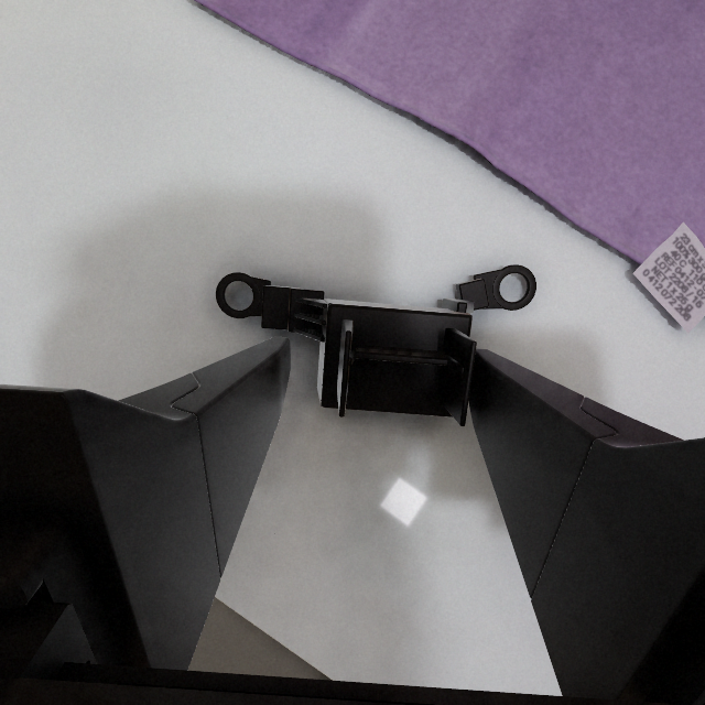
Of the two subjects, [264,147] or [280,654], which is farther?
[280,654]

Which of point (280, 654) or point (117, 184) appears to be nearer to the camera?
point (117, 184)

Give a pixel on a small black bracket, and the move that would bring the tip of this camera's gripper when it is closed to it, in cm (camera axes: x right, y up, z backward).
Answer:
(371,349), offset (-0.2, 0.3, 0.2)

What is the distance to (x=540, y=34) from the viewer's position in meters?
0.153

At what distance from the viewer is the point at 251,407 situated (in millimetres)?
81

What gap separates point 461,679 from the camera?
0.132 metres

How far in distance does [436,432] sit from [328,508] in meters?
0.045

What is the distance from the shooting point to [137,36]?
6.13 inches

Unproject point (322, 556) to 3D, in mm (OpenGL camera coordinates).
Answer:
(-10, -69, -136)

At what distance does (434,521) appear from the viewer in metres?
0.137

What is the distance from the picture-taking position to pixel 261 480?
0.139m

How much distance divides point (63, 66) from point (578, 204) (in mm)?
200

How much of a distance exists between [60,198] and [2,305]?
1.72 inches

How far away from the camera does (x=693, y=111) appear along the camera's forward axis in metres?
0.151

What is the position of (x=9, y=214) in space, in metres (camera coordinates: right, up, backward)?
(-0.126, 0.051, -0.148)

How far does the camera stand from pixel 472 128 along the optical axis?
0.147 meters

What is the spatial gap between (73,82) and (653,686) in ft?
0.753
